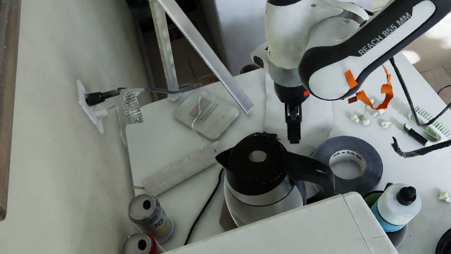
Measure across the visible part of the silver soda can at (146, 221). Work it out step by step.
Actual size ≈ 6.3 cm
Endpoints: (138, 229), (162, 207)
Size in pixels = √((162 − 138)² + (229 − 207)²) = 33 px
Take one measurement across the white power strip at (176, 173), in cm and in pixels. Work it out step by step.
Actual size ≈ 20.5 cm
Endpoints: (145, 190), (223, 148)
Size in pixels = √((223 − 145)² + (190 − 148)²) = 89 px
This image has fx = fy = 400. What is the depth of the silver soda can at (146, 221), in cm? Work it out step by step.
Depth = focal length × actual size / size in pixels = 400 × 6.3 / 33 = 76.4 cm
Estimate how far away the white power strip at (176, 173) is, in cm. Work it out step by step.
Depth = focal length × actual size / size in pixels = 400 × 20.5 / 89 = 92.1 cm
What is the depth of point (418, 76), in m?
1.055
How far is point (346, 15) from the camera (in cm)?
63.3
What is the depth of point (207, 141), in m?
1.013
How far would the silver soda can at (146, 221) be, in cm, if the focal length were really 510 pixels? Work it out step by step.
Depth = focal length × actual size / size in pixels = 510 × 6.3 / 33 = 97.4 cm
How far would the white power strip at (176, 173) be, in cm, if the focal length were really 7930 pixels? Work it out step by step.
Depth = focal length × actual size / size in pixels = 7930 × 20.5 / 89 = 1826.6 cm
